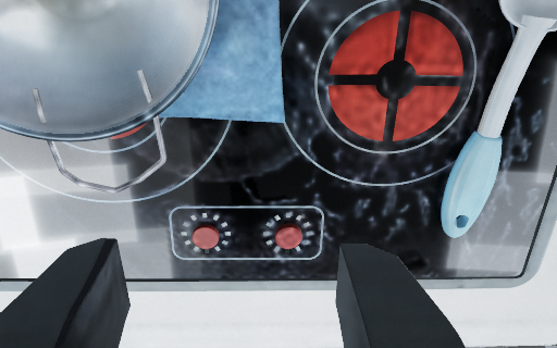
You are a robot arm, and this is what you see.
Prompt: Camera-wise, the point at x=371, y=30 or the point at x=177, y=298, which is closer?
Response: The point at x=371, y=30

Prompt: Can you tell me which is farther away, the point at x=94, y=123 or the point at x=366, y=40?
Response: The point at x=366, y=40

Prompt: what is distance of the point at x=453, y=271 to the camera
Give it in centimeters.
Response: About 22.9 centimetres

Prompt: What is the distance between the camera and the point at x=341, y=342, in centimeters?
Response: About 25.5 centimetres

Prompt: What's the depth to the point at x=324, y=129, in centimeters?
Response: About 19.3 centimetres

